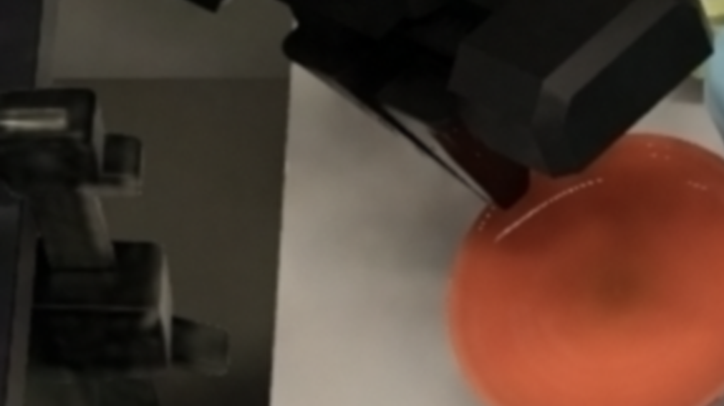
Input: please estimate depth for point x=152, y=155
[centimetres] Tell me briefly.
Output: It's roughly 180.2 centimetres from the lens.
Input: Compared with the orange plate at x=657, y=313, is point x=256, y=147 closer to the camera? Write 1 for yes and 0 for no.
Output: 0
Input: depth from camera for point x=437, y=119
[centimetres] Tell me briefly.
Output: The depth is 84.3 centimetres.
